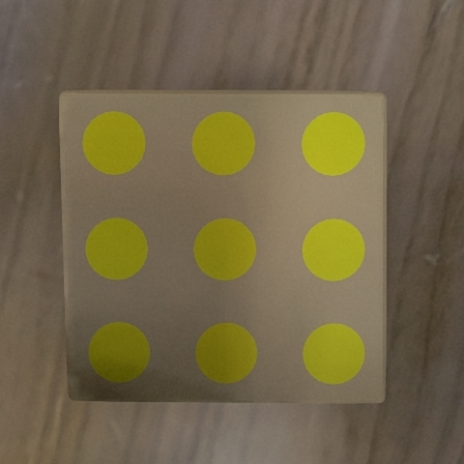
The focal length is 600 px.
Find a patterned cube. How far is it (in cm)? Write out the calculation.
Position in the image: (217, 282)
Edge pixels: (63, 246), (386, 246)
Apparent size = 386 - 63 = 323 px
Physical size ≈ 5.7 cm
Depth = focal length × physical size / apparent size = 600 × 5.7 / 323 = 10.6 cm
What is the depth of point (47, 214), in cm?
16.2
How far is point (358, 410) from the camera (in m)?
0.16
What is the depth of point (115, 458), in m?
0.17
